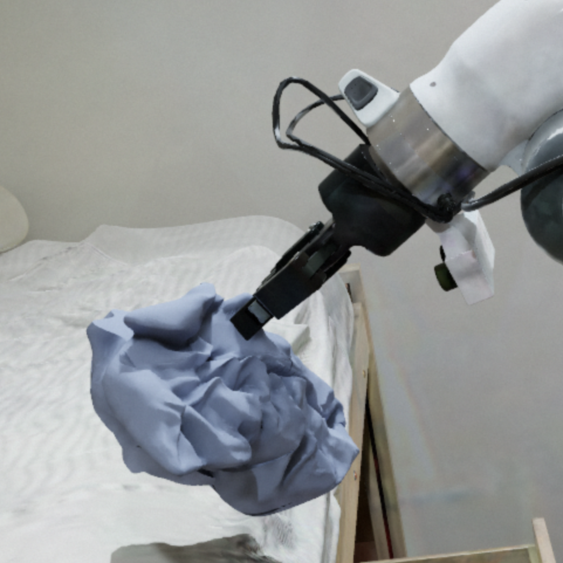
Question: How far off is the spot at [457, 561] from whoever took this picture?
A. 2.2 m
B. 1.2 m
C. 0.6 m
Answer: A

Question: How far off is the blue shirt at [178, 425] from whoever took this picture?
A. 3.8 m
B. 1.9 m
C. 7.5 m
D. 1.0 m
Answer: D

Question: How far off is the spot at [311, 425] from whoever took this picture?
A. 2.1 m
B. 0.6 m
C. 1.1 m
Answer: C

